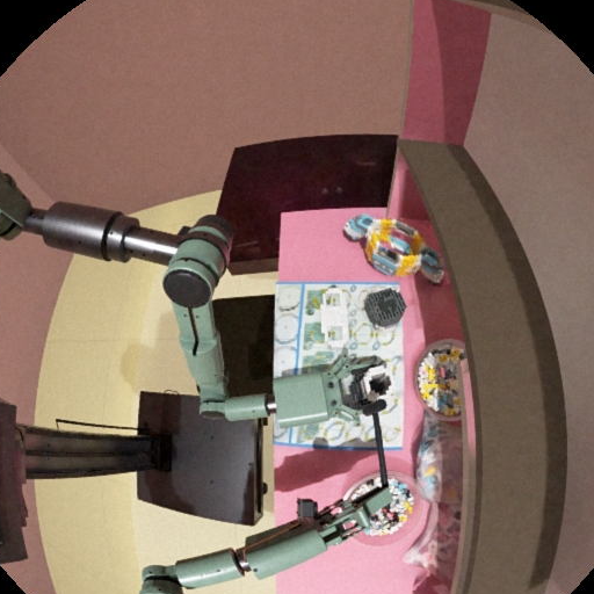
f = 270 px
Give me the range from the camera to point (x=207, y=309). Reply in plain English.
320mm, roughly.

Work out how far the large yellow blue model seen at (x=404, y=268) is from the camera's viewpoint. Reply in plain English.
584mm from the camera.

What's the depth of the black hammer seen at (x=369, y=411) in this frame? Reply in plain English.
I'd say 362mm.

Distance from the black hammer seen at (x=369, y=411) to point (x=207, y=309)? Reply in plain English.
Approximately 275mm.

